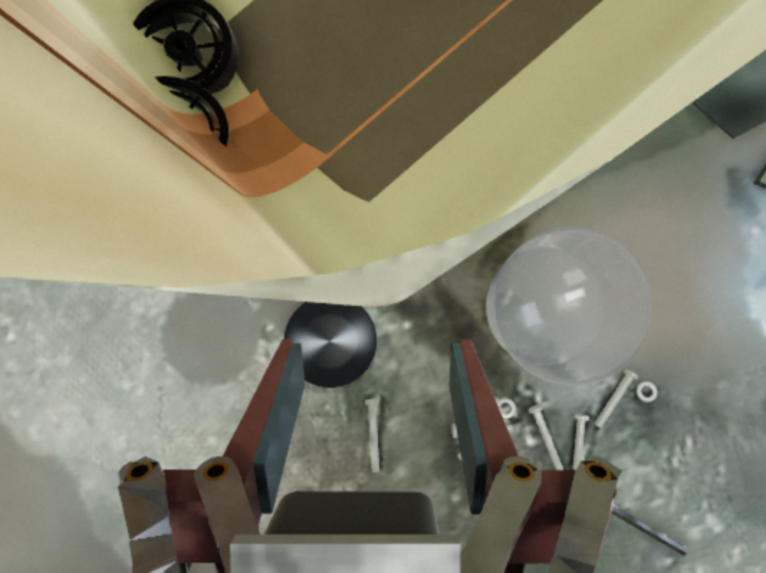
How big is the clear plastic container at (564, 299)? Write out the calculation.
True size ≈ 7.1 cm
Edge pixels: (516, 250), (629, 363)
Size in the image = √((629 - 516)² + (363 - 250)²) = 160 px
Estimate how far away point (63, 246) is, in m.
0.033
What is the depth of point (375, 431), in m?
0.246
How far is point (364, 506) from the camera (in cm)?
7.1
